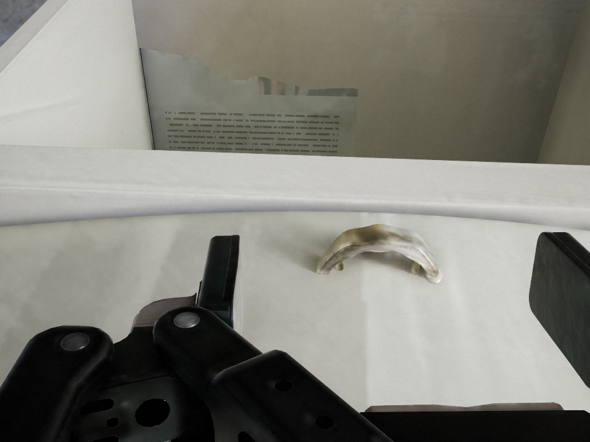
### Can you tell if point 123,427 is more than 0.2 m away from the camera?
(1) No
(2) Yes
1

